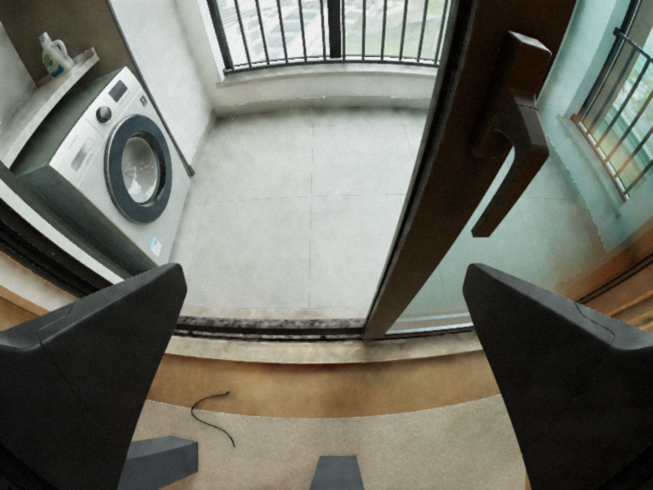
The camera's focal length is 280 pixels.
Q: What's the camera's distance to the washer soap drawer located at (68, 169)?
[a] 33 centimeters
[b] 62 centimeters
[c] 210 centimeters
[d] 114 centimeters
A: b
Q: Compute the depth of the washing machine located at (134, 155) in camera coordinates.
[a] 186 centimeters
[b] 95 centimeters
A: b
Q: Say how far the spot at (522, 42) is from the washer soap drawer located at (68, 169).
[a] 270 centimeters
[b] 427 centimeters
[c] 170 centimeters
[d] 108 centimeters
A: d
